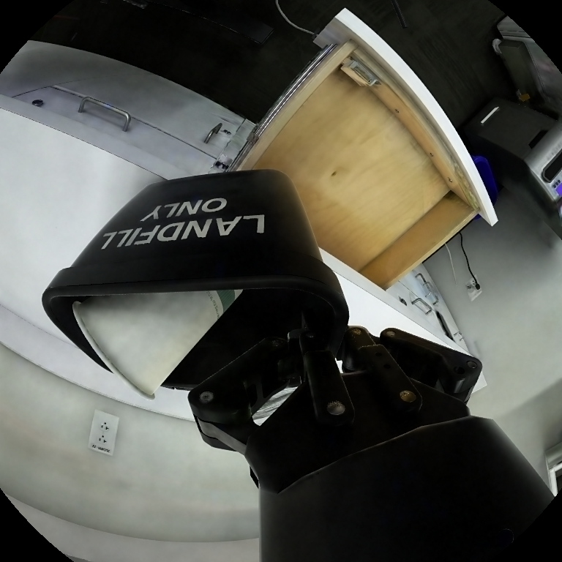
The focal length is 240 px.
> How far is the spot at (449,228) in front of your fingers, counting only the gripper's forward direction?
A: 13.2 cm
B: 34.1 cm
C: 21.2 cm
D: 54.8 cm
C
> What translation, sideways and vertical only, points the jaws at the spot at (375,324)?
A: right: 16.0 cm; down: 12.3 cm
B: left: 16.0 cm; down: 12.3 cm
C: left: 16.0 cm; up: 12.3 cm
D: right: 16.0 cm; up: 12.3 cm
A
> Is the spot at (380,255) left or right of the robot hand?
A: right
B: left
A
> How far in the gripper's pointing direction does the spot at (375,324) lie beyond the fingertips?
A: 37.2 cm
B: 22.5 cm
B
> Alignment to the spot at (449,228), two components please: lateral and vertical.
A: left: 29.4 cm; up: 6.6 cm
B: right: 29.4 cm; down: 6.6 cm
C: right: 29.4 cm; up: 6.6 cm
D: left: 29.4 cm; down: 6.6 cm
C
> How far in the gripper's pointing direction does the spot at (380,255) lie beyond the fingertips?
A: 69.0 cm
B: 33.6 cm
B
